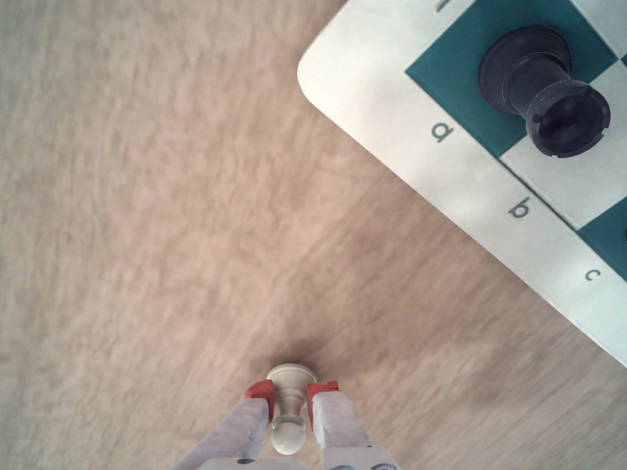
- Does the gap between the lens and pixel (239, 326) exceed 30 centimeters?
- No
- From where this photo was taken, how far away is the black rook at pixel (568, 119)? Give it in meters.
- About 0.121 meters
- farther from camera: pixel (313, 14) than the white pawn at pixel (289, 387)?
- No
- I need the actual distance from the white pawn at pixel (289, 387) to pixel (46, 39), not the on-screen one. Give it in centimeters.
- About 13.9 centimeters
